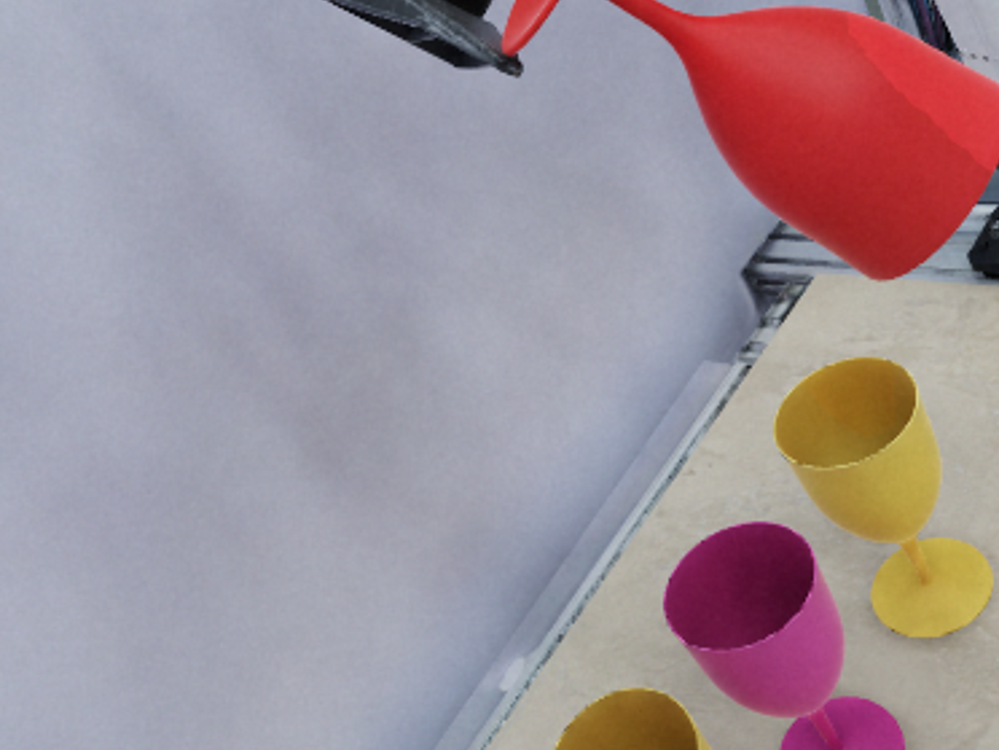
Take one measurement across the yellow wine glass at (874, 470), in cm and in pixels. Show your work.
True size ≈ 18.3 cm
Endpoints: (823, 368), (955, 631)
Size in the image = √((955 - 823)² + (631 - 368)²) = 294 px
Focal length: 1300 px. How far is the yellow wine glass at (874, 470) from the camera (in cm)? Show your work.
Distance = focal length · true size / size in the image = 1300 · 18.3 / 294 = 80.9 cm
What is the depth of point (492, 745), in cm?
89.3
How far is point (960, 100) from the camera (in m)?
0.46
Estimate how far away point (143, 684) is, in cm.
77.1
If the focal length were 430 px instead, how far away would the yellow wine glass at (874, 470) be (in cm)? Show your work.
Distance = focal length · true size / size in the image = 430 · 18.3 / 294 = 26.8 cm
